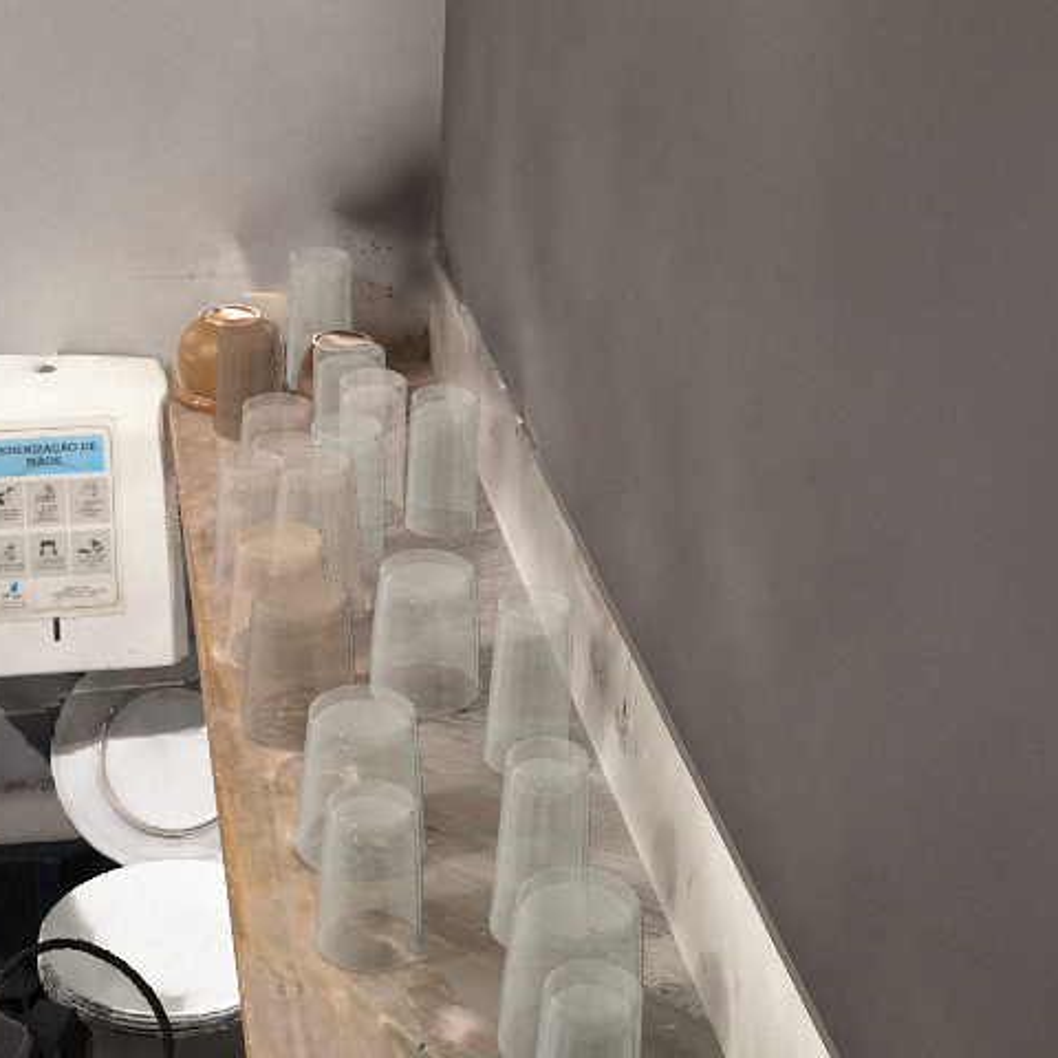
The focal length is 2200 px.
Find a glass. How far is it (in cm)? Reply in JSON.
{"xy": [450, 472], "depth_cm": 199.5}
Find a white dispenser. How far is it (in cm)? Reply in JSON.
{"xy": [7, 510], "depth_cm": 225.8}
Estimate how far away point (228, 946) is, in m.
2.348
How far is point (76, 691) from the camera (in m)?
2.483
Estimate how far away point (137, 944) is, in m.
2.344
